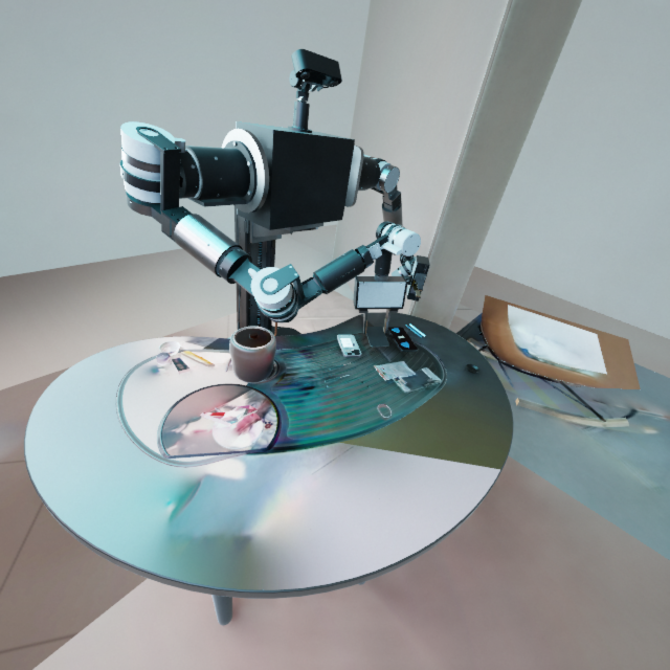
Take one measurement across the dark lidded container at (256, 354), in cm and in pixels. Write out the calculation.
Real span ≈ 11.0 cm
Edges: (230, 354), (275, 354)
Apparent span = 275 - 230 = 45 px
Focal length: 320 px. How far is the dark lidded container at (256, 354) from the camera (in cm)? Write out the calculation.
Distance = focal length × real span / apparent span = 320 × 11.0 / 45 = 78.2 cm
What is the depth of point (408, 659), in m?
0.949
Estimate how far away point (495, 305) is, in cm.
204.6
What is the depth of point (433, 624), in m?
1.025
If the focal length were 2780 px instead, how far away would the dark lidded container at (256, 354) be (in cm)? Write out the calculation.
Distance = focal length × real span / apparent span = 2780 × 11.0 / 45 = 679.6 cm
